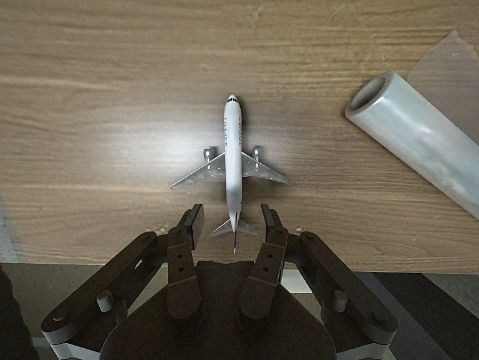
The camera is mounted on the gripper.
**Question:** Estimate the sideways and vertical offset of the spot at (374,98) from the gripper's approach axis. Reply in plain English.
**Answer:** It's 11.6 cm right and 9.8 cm up.

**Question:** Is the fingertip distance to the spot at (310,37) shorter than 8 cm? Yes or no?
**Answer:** no

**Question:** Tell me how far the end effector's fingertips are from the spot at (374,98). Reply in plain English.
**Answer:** It measures 15.2 cm.

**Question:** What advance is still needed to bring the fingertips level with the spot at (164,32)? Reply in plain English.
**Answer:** Around 5.4 cm to go.

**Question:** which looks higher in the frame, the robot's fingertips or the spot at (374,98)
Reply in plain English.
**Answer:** In the frame, the spot at (374,98) appears higher than the robot's fingertips.

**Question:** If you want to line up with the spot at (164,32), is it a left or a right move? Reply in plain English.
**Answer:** Looks like left.

